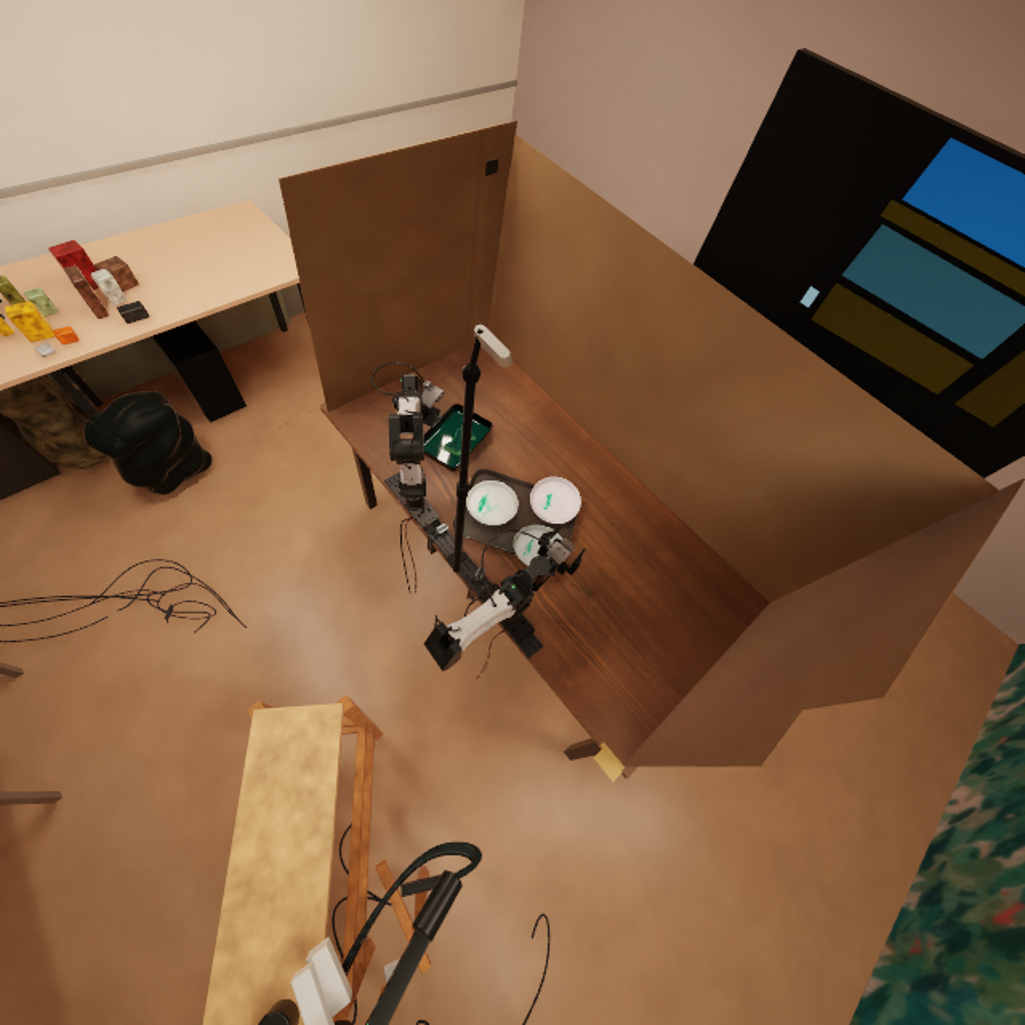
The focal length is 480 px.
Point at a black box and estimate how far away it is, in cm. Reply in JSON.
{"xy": [200, 381], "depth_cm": 243.3}
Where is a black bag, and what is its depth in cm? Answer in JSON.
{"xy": [135, 447], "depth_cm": 207.2}
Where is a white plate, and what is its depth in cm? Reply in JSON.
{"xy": [503, 503], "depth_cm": 173.4}
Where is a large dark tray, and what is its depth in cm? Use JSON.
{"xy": [524, 514], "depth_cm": 173.0}
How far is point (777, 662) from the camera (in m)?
1.152
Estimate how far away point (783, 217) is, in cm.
111.8
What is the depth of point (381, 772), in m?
1.936
